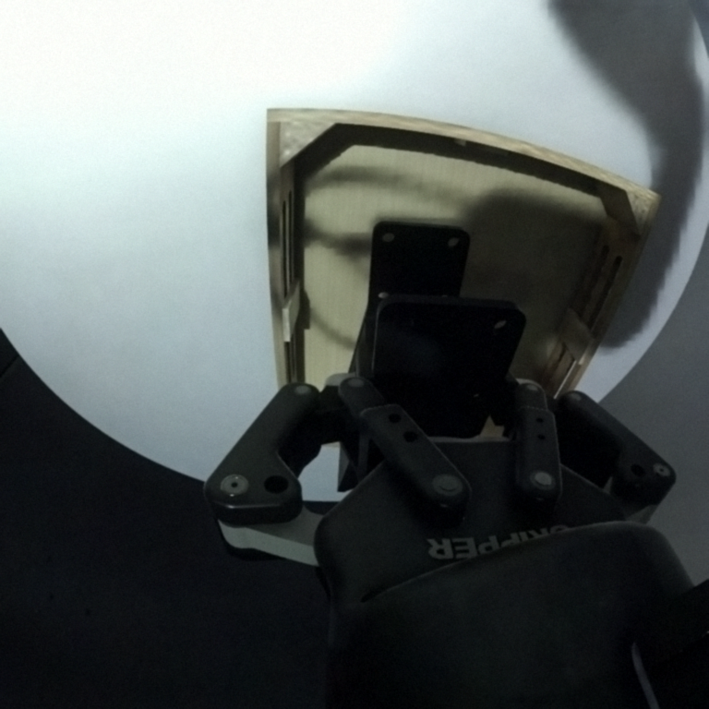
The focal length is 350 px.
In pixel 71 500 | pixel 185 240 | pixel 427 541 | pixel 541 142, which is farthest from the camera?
pixel 71 500

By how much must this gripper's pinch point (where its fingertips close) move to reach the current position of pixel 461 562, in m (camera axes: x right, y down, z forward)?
(-0.020, 0.026, -0.130)

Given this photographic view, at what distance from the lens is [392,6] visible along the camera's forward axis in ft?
0.496

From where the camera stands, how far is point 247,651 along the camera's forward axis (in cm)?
55.8

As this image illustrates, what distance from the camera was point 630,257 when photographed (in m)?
0.209

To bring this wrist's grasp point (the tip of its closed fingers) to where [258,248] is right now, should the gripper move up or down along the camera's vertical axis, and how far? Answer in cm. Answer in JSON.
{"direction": "up", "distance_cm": 9.0}

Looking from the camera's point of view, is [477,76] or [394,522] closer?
[394,522]

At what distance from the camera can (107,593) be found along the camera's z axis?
500mm

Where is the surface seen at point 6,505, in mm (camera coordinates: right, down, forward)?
(-816, 354, 476)

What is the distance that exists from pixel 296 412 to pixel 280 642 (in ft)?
2.723

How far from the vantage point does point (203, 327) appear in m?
0.324

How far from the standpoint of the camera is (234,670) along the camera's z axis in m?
0.510

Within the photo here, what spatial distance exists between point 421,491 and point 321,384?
0.296m

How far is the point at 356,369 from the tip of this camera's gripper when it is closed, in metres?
0.045

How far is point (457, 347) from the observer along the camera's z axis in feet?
0.415

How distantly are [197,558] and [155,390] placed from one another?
1.752ft

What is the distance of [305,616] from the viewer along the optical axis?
680 millimetres

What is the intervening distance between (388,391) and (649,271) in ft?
1.075

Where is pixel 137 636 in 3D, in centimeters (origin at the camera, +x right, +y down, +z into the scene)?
(-45.8, 59.4, 46.6)

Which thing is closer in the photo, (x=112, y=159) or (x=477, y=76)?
(x=477, y=76)

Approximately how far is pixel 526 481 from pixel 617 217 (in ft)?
0.875

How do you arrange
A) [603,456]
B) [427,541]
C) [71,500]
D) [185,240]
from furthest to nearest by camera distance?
[71,500] → [185,240] → [603,456] → [427,541]

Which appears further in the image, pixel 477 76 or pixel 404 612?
pixel 477 76

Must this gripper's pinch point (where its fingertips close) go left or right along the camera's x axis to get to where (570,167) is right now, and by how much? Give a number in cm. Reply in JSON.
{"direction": "right", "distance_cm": 10.3}

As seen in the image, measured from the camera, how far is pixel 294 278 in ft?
0.940

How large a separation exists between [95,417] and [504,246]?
0.581 meters

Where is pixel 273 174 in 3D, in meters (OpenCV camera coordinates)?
(-0.048, -0.108, 0.188)
